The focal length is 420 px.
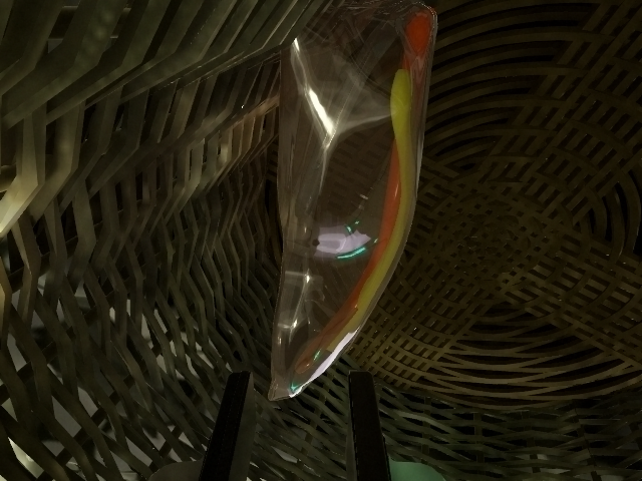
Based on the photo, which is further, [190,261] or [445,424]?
[445,424]

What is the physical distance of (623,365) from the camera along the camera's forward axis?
6.48 inches

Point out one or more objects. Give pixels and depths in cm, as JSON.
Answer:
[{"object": "wicker basket", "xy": [189, 91], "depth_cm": 7.6}]

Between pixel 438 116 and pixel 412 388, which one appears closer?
pixel 438 116

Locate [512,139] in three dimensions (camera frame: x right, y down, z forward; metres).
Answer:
(0.058, -0.031, 0.129)

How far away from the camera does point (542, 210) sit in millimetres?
138

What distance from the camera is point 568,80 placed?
0.379ft

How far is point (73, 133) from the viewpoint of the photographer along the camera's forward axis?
0.058 meters

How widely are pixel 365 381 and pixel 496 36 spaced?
0.099 m

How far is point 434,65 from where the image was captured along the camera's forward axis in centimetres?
12.9

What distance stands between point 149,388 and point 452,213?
0.371 feet

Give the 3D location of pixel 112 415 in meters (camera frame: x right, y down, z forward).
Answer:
(-0.056, 0.047, 0.114)

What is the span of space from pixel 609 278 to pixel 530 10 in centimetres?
9.2

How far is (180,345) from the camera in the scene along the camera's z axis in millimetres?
136

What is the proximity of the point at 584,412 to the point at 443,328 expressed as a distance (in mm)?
69

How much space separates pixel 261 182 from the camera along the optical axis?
0.157 metres

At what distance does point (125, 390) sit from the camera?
0.382 ft

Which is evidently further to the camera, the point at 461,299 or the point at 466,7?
the point at 461,299
